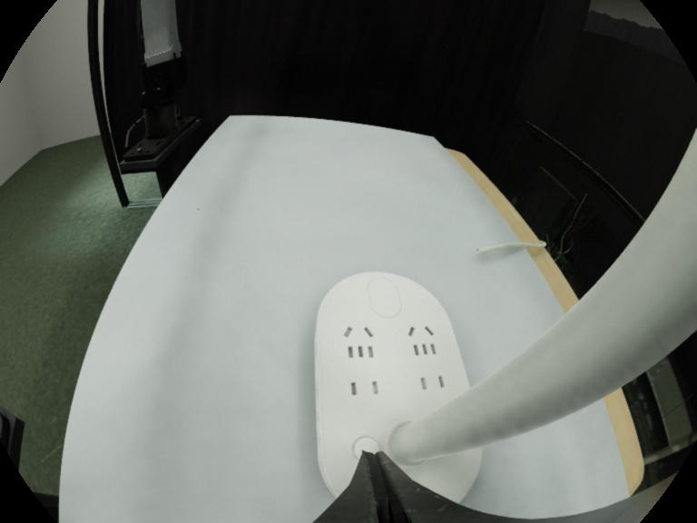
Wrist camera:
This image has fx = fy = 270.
[INFO] deeper object, pixel x=374, y=306 vs pixel x=368, y=496: Pixel x=374, y=306
[INFO] camera distance pixel x=396, y=456 minus pixel x=548, y=422: 7 centimeters
[INFO] depth to pixel x=506, y=218: 43 centimeters
[INFO] pixel x=529, y=399 depth (from camera): 4 centimeters
[INFO] distance camera to pixel x=161, y=35: 24 centimeters
[INFO] pixel x=374, y=306 / pixel x=548, y=422 distance: 14 centimeters
